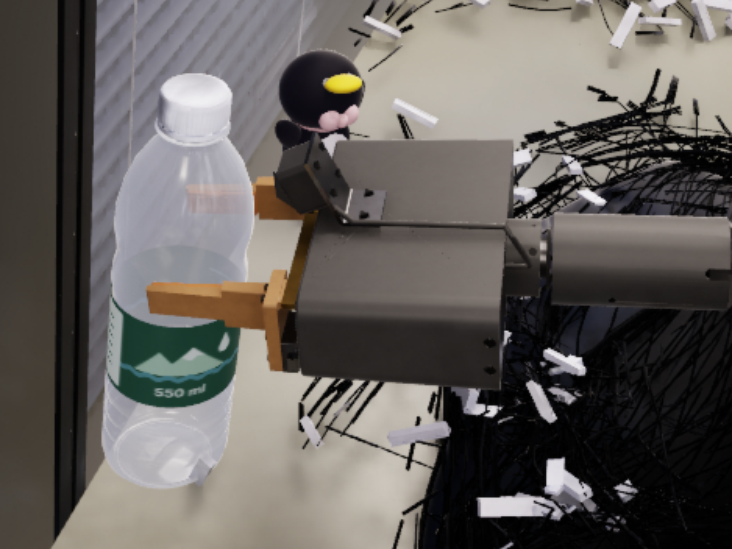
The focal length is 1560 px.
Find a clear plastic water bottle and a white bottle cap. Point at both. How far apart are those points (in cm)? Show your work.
Clear plastic water bottle: at (195, 217), depth ≈ 69.5 cm
White bottle cap: at (191, 106), depth ≈ 67.6 cm
Offset across the image ≈ 4.8 cm
Depth offset = 69.5 - 67.6 = 1.9 cm
Total distance = √(offset across the image² + depth offset²) = √(4.8² + 1.9²) = 5.2 cm
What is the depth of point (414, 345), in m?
0.662
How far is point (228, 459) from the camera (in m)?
0.819
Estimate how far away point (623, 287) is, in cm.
69.1
